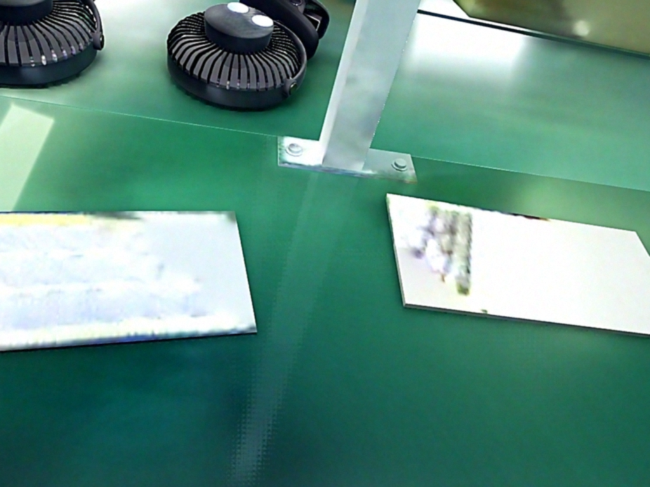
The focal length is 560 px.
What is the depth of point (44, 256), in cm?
40.9
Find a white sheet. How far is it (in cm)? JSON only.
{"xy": [543, 287], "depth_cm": 50.4}
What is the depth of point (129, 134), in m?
0.527
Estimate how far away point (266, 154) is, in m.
0.553
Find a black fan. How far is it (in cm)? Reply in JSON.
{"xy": [249, 38], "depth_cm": 58.1}
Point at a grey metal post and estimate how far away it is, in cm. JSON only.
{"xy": [371, 47], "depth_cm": 46.7}
